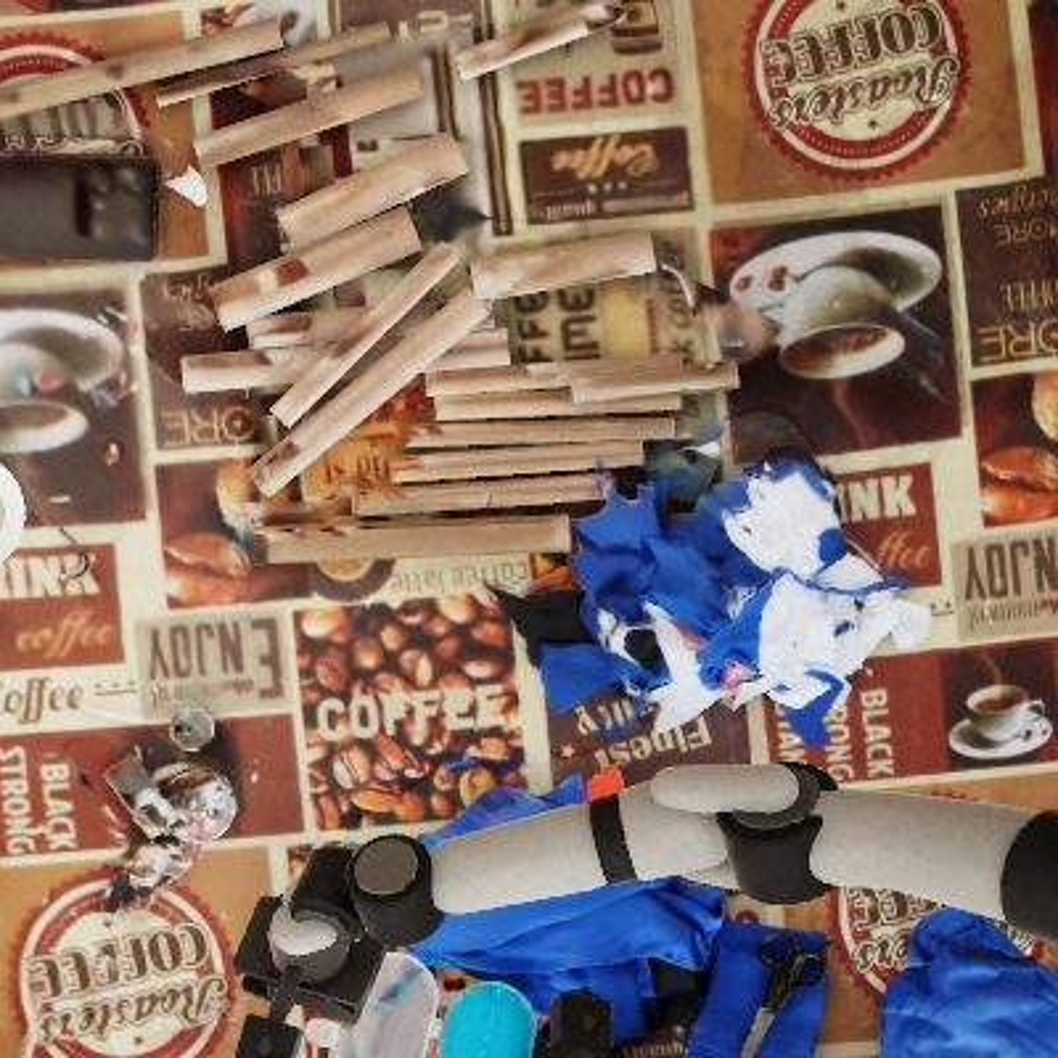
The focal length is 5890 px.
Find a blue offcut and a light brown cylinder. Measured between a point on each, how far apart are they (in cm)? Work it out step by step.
Blue offcut: at (564, 665), depth ≈ 450.0 cm
Light brown cylinder: at (384, 376), depth ≈ 447.6 cm
Difference across the image ≈ 26.0 cm
Depth difference = 450.0 − 447.6 = 2.4 cm
Total distance = √(difference across the image² + depth difference²) = √(26.0² + 2.4²) = 26.1 cm
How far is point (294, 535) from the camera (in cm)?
449.4
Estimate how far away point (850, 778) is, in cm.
448.9
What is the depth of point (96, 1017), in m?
4.514
